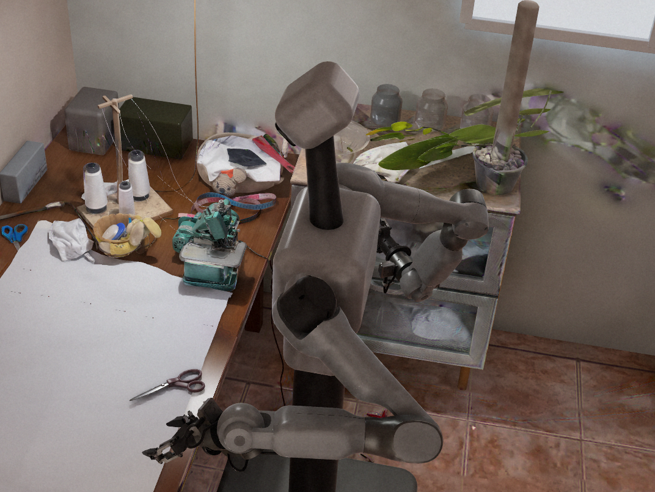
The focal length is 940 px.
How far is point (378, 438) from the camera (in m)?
1.86
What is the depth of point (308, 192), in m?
2.02
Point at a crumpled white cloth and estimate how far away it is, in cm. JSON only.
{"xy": [65, 236], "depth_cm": 286.9}
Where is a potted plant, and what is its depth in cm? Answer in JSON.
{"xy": [493, 171], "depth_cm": 284.0}
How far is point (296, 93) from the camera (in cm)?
188.5
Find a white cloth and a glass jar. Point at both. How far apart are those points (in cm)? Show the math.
White cloth: at (215, 161), depth ≈ 310.8 cm
Glass jar: at (428, 108), depth ≈ 314.4 cm
Difference across the image ≈ 72.7 cm
Depth difference = 314.4 - 310.8 = 3.6 cm
Distance = √(difference across the image² + depth difference²) = √(72.7² + 3.6²) = 72.8 cm
